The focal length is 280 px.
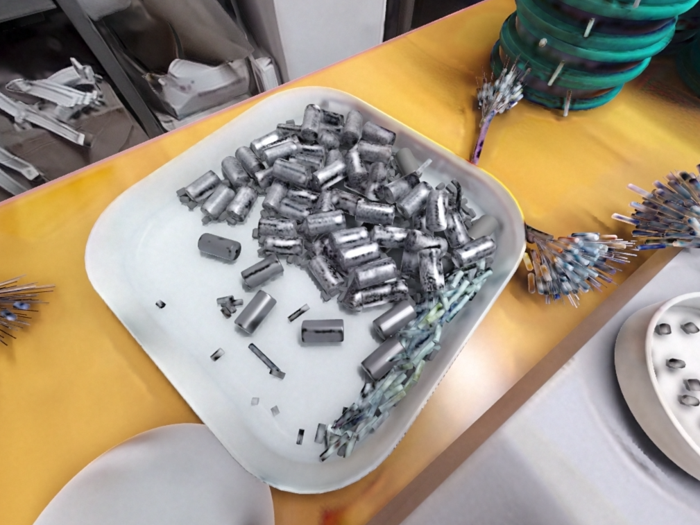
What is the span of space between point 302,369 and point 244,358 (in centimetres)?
2.2

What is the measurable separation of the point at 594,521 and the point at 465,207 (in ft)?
0.352

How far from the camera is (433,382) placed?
0.282 ft

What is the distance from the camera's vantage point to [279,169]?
122 mm

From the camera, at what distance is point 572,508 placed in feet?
0.240

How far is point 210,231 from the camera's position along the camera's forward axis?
0.126m

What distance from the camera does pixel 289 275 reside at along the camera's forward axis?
11.7cm

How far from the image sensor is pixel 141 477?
67 mm

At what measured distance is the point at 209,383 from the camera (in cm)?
9.4

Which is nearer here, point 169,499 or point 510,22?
point 169,499

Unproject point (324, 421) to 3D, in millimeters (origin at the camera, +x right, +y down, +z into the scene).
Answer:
(-9, 54, 95)

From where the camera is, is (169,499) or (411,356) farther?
(411,356)

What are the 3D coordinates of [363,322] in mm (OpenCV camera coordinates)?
(5, 23, 109)

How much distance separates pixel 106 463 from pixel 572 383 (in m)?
0.131

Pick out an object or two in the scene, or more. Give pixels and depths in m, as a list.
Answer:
- grey metal cylinder (320,225): 0.110 m

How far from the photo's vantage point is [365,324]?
10.8 cm

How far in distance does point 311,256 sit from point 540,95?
162mm
